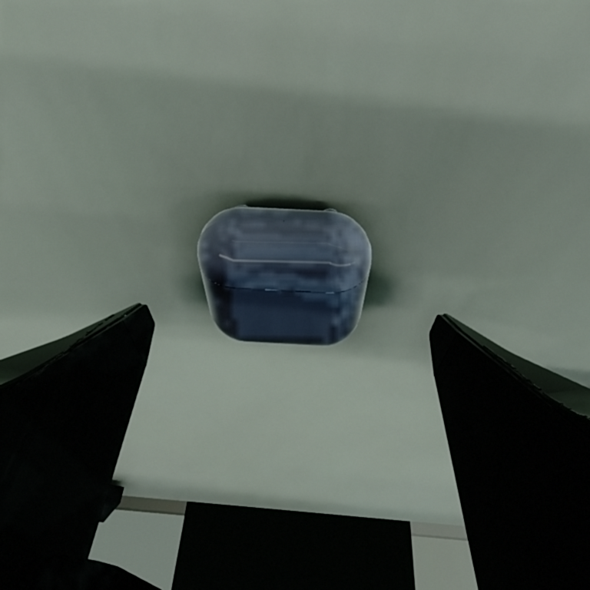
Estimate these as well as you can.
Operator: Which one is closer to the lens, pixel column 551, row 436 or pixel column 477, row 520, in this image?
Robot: Pixel column 551, row 436.
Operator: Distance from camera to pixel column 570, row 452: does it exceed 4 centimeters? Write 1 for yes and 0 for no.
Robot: 1
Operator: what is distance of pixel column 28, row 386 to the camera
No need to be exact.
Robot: 9 centimeters.
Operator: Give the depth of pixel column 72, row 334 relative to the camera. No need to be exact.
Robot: 11 centimeters.
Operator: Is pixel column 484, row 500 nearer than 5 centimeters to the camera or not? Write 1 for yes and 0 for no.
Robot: 0
